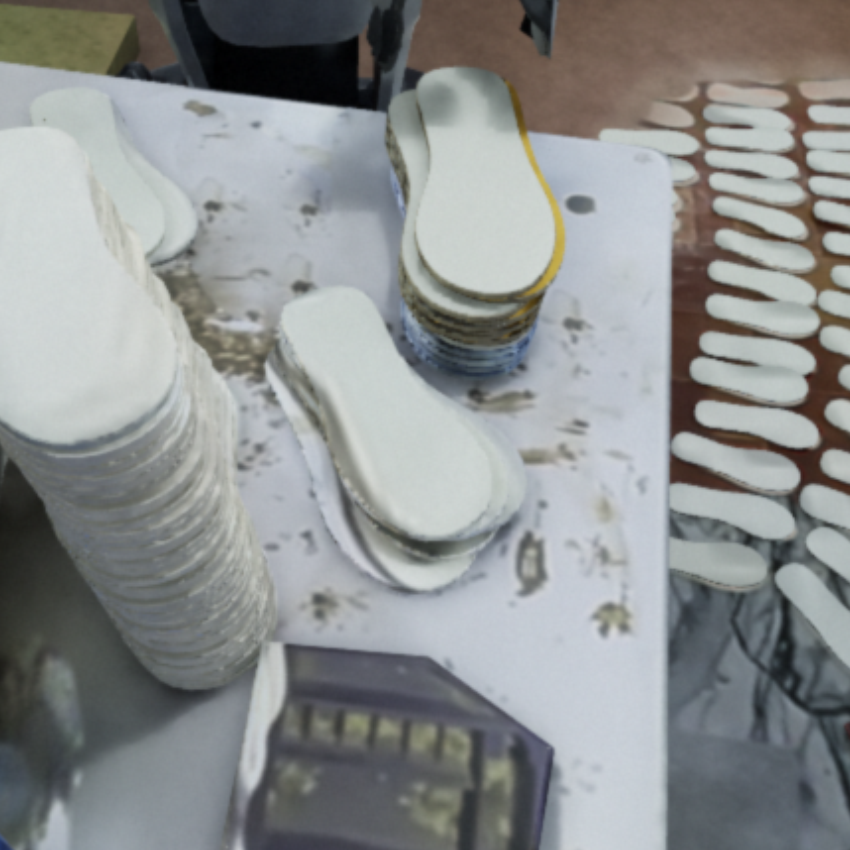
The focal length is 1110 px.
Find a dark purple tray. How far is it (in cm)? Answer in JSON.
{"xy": [403, 732], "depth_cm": 47.1}
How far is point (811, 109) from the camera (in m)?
2.136
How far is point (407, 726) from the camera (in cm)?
47.2
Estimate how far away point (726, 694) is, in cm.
138.8
